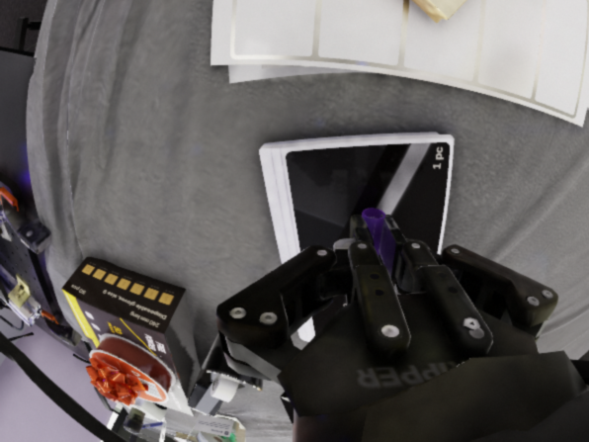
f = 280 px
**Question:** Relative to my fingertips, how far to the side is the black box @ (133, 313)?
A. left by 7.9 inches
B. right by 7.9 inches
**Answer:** A. left by 7.9 inches

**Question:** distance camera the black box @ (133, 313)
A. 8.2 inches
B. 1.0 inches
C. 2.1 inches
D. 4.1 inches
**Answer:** A. 8.2 inches

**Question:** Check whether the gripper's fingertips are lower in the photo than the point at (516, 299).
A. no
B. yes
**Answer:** A. no

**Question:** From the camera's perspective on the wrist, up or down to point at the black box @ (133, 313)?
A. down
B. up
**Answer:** A. down

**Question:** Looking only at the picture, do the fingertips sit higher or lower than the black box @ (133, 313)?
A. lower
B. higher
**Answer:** B. higher

